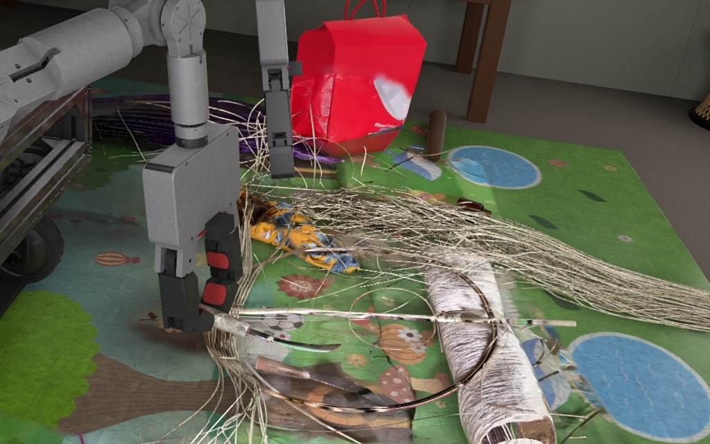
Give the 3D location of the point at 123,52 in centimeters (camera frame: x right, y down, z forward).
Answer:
(-26.4, -19.4, 98.8)

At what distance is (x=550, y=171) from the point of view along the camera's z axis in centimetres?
249.4

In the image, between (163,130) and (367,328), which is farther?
(163,130)

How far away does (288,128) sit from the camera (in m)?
1.42

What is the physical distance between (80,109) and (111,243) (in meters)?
0.37

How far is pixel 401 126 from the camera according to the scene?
92.19 inches

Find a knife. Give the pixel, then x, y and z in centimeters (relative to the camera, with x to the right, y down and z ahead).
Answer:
(283, 368), at (-11.8, 24.1, 142.5)

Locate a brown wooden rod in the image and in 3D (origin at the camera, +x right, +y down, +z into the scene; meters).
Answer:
(437,115), at (0.254, -0.326, 2.647)

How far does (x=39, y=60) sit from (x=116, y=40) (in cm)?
8.9

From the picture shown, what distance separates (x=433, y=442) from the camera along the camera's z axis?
1.33 m

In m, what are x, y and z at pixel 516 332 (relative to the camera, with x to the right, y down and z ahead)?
(0.310, 0.213, 1.664)

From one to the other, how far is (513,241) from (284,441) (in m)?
0.85

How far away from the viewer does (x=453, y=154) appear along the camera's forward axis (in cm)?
250.8

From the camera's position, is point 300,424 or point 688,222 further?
point 688,222

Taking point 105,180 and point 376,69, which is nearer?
point 105,180

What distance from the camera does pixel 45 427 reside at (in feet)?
4.09

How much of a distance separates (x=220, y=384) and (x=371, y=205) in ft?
2.27

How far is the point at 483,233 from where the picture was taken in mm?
1890

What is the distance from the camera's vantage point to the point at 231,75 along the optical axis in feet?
9.59
